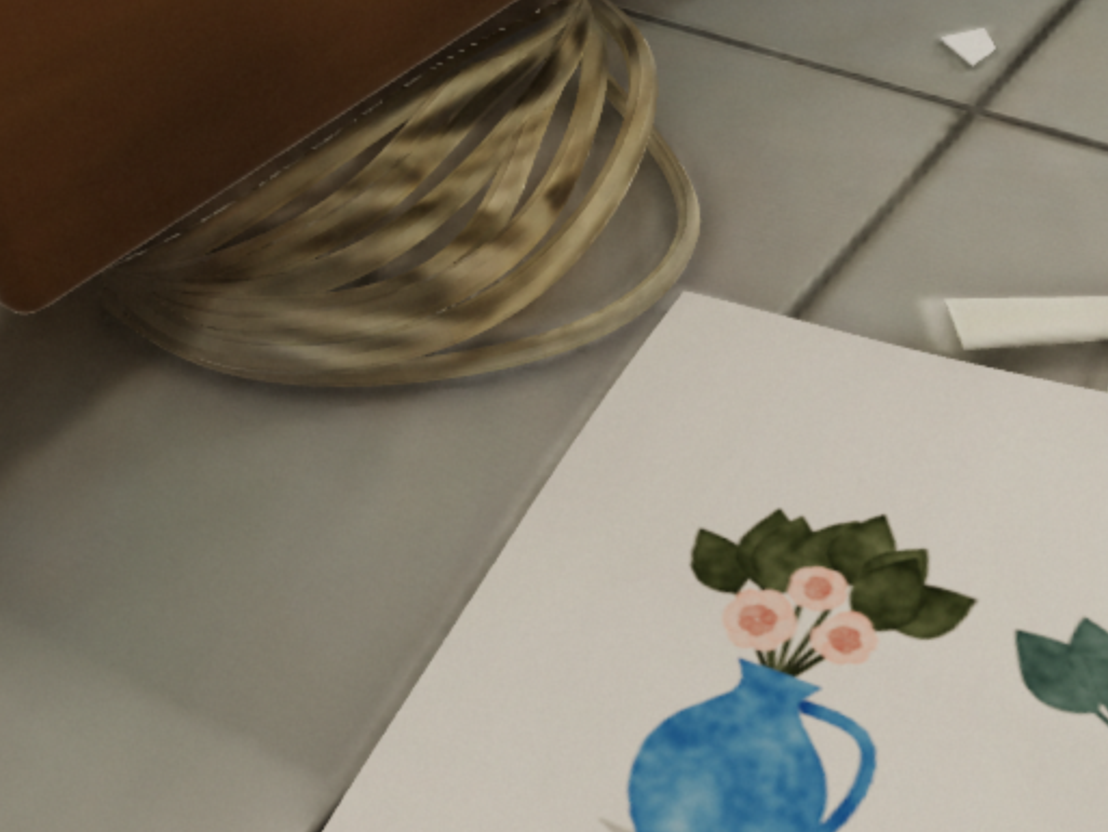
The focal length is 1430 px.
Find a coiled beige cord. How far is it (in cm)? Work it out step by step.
Location: (271, 282)
Edge pixels: (231, 374), (654, 120)
Size in the image = √((654 - 231)² + (374 - 120)²) = 493 px
Actual size ≈ 12.4 cm
Depth = focal length × actual size / size in the image = 1430 × 12.4 / 493 = 36.0 cm
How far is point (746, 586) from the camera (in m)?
0.288
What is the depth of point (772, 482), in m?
0.310
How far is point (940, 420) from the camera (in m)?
0.322
